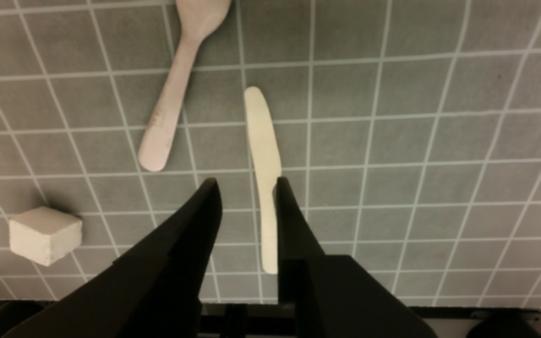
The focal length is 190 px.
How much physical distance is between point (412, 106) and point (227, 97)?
13.6 cm

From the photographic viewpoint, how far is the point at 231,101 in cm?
14.0

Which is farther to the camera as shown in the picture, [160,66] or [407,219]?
[407,219]

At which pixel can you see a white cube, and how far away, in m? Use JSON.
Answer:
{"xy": [40, 226], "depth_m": 0.154}

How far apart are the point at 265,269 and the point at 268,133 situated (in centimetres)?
13.6

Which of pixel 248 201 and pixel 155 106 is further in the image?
pixel 248 201

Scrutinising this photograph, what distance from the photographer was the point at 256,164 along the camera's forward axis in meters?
0.15

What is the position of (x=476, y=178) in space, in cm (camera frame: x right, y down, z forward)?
(17.1, 0.8, 15.7)

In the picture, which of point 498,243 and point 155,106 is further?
point 498,243

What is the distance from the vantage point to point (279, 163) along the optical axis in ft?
0.50

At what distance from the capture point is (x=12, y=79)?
0.451 feet

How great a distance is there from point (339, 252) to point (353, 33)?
0.599 ft

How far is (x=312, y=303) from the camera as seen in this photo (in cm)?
4.0

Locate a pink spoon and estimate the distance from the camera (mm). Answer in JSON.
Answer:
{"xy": [198, 19], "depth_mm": 116}

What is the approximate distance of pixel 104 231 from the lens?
0.18 m

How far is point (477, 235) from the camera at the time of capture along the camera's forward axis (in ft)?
0.58

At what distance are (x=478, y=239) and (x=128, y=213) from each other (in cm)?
33.0

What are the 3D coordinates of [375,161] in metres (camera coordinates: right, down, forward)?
(0.086, -0.006, 0.154)

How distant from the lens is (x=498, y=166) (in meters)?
0.15

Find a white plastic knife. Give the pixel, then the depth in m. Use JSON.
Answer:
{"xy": [271, 166], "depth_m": 0.153}
